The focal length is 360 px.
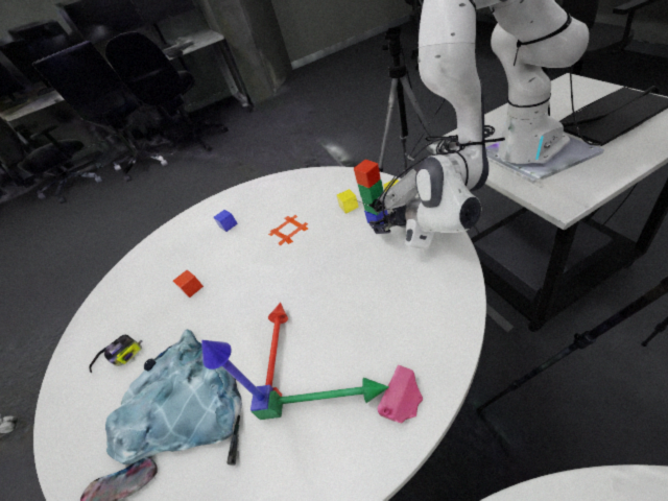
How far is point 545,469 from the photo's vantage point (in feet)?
3.718

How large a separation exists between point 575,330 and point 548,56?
1.102m

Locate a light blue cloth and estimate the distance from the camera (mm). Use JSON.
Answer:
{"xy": [164, 394], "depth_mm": 817}

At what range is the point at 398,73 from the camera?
1.438 m

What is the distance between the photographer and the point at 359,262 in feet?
3.242

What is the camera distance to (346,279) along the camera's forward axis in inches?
37.73

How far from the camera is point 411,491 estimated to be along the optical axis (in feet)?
3.929

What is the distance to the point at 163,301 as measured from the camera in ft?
3.551

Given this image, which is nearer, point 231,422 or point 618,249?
point 231,422

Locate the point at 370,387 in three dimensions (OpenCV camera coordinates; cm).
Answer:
(7.1, 26.7, 69.0)

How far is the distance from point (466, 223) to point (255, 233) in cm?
70.8

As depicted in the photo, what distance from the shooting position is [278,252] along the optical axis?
43.56 inches

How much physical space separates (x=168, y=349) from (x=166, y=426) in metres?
0.193

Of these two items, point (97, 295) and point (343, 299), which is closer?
point (343, 299)

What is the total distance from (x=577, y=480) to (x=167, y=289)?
1.083m

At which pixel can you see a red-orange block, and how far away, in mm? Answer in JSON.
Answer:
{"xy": [190, 285], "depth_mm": 1048}

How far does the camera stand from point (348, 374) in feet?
2.518

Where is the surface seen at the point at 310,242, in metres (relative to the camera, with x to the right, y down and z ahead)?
(-0.069, -0.023, 1.099)

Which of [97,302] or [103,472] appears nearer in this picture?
[103,472]
